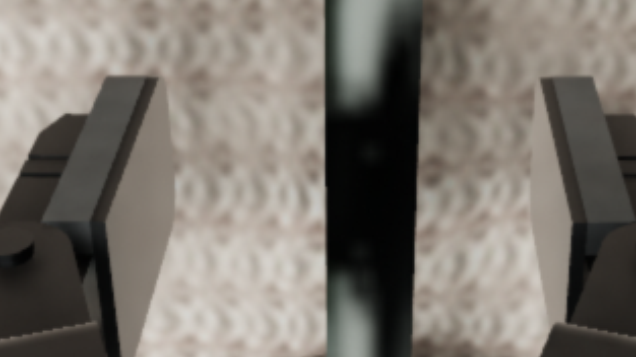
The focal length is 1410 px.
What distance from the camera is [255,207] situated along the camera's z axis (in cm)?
20.8

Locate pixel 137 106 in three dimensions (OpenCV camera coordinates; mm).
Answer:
(-21, -9, 168)

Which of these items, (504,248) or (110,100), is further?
(504,248)

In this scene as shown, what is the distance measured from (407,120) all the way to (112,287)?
0.039m

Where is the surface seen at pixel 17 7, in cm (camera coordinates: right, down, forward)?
(-4.1, -2.3, 19.4)

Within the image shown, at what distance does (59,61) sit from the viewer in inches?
7.77

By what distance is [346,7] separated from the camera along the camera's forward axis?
6.32 inches

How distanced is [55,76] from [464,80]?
0.057 meters

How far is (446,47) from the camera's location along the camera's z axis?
7.61 inches

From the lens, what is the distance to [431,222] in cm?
20.7

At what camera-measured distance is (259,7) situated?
19.2cm

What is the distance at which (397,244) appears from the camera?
0.167 meters

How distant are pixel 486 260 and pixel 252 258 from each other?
0.035m

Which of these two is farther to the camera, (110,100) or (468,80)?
(468,80)

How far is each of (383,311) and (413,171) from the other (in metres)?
0.018

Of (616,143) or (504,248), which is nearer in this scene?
(616,143)

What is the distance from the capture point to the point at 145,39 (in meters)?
0.195

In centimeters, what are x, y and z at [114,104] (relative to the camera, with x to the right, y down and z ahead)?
(-2.4, -0.9, 16.9)

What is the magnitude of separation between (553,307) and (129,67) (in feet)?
0.235

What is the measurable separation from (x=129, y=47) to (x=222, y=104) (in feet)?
0.050

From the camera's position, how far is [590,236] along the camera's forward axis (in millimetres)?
144
